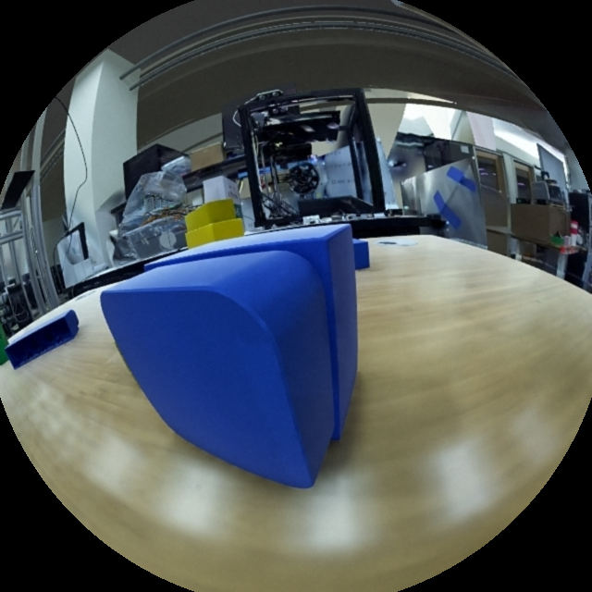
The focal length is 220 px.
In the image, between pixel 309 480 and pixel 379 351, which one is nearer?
pixel 309 480

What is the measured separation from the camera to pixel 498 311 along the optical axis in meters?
0.105

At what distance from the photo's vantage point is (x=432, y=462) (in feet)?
0.139

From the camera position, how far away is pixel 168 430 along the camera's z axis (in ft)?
0.218

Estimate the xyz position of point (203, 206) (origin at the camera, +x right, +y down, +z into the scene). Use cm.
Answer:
(-8.6, -8.3, 17.5)

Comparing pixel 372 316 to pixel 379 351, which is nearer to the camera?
pixel 379 351

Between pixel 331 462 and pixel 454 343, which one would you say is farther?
pixel 454 343

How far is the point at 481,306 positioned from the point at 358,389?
0.120 metres

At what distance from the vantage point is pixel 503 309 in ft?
0.344

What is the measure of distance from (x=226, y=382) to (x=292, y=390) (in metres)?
0.011

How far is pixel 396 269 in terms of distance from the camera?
0.224 metres

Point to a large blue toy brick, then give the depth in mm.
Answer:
(233,340), 25 mm

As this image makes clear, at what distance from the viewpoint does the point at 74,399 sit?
2.92 inches

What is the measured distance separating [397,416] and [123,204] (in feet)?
6.002

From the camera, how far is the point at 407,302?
0.145 meters

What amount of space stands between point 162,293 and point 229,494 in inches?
2.44

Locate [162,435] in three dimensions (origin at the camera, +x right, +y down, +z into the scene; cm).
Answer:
(-5.5, 5.7, 6.4)

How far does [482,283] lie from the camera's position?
5.95 inches
